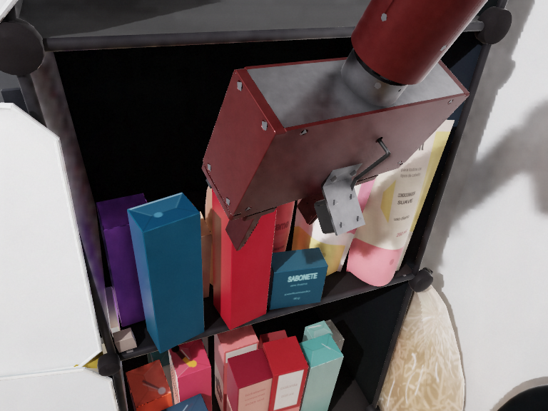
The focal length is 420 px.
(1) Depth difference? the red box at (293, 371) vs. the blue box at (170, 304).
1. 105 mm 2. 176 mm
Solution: 2
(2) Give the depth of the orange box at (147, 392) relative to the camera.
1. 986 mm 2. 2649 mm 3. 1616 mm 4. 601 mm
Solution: 4
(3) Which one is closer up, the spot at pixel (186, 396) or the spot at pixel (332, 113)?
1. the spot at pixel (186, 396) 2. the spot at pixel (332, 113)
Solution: 2
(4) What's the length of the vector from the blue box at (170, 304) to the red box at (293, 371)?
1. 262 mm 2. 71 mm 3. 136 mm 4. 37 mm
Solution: 1
